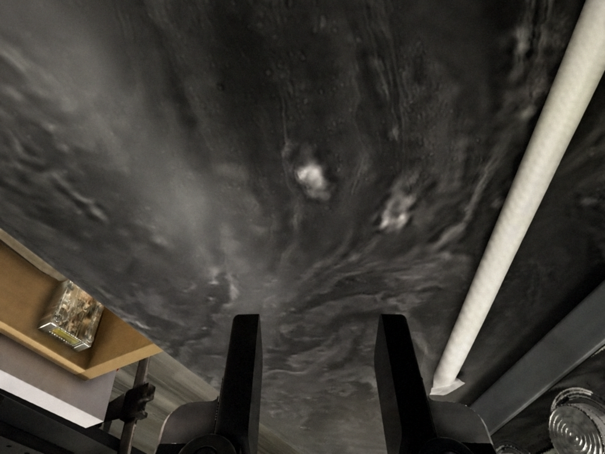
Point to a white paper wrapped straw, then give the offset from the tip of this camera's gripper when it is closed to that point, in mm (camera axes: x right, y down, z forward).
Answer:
[523,204], offset (77, -41, 24)

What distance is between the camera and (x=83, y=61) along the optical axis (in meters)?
0.105

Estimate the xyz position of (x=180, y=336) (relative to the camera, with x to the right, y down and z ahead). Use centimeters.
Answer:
(-5.7, 5.2, 18.6)

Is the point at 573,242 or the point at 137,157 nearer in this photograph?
the point at 137,157

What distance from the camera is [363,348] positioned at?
0.697 feet

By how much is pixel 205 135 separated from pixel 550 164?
0.377ft

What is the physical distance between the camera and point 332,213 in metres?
0.149

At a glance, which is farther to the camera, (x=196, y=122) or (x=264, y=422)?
(x=264, y=422)

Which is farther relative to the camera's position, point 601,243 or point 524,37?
point 601,243

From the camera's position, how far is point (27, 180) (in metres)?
0.125

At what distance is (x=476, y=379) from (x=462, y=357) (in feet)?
0.185

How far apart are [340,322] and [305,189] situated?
3.26 inches

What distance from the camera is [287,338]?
0.649ft

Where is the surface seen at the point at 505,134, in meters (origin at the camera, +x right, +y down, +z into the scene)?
(0.070, -0.032, 0.136)

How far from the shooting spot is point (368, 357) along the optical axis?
8.63 inches

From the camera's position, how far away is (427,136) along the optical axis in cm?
13.3

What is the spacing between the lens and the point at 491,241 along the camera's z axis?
6.44 inches

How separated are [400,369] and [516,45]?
9.9 centimetres
